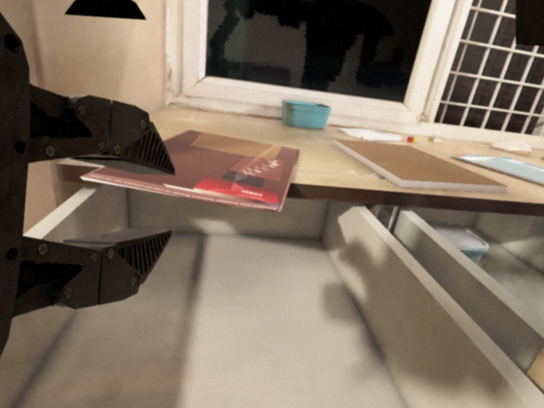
Question: From where this photo was taken, how far away is the light blue book @ column 525, row 168? Roughly is fine.
Answer: I'd say 26in.

Question: Is the brown book @ column 430, row 172 or the empty light blue tub @ column 311, row 119 the nearer one?
Answer: The brown book is closer.

Question: So which is further, pixel column 18, row 225 or pixel column 114, row 27?
Answer: Pixel column 114, row 27 sits farther back.

Question: I want to know how far the dark red brown brochure @ column 233, row 161 is from the camera. Roughly is fine.
Answer: The dark red brown brochure @ column 233, row 161 sits about 17in away.

Question: In the actual world, the dark red brown brochure @ column 233, row 161 is how far from the empty light blue tub @ column 311, row 119? Roughly is fine.
Answer: It's about 18in.

Question: How much is the distance from the white rectangular lid @ column 369, row 132 to the brown book @ column 430, row 172? Roughly is fine.
Answer: Just about 18in.

